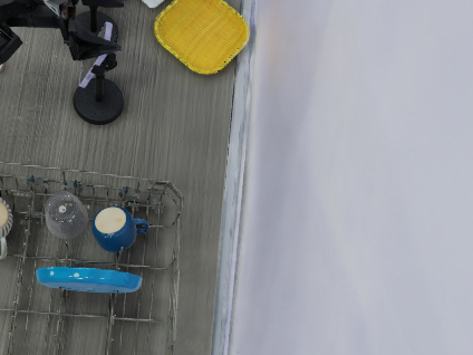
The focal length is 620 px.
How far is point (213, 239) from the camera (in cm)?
135.5
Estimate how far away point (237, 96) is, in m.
1.48
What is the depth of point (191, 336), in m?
1.28
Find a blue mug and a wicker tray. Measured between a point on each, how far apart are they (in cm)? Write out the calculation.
Blue mug: pixel (112, 224), depth ≈ 120.0 cm
Wicker tray: pixel (206, 30), depth ≈ 150.2 cm
Gap in the image plane ≈ 49.0 cm
Depth gap = 150.2 − 120.0 = 30.2 cm
Distance = √(gap in the image plane² + depth gap²) = √(49.0² + 30.2²) = 57.6 cm
